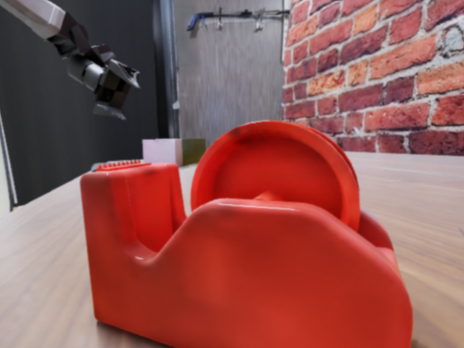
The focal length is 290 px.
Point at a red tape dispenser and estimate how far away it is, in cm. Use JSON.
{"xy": [325, 322], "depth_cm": 5.5}
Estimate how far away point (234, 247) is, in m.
0.06
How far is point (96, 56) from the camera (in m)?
0.70
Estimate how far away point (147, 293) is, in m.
0.08
